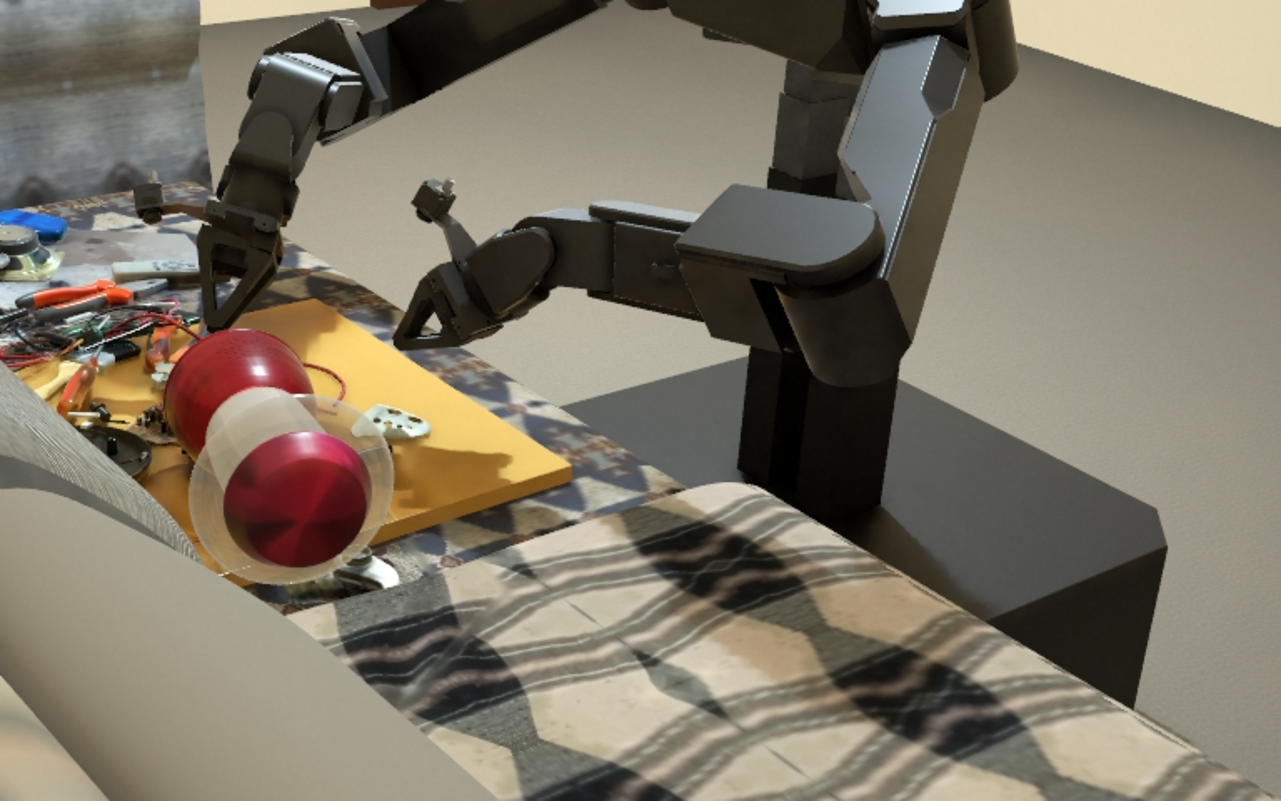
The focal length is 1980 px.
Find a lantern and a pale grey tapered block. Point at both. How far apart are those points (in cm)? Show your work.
Lantern: at (286, 504), depth: about 148.2 cm
Pale grey tapered block: at (122, 272), depth: about 206.9 cm
Difference in the image plane: about 34.8 cm
Depth difference = 206.9 - 148.2 = 58.7 cm
Straight-line distance = sqrt(difference in the image plane^2 + depth difference^2) = sqrt(34.8^2 + 58.7^2) = 68.2 cm
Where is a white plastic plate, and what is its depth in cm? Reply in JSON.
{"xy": [404, 426], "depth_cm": 177.2}
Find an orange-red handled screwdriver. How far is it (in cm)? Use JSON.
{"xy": [79, 382], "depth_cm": 177.9}
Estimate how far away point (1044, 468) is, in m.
2.247
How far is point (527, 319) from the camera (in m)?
3.174
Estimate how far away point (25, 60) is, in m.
2.231
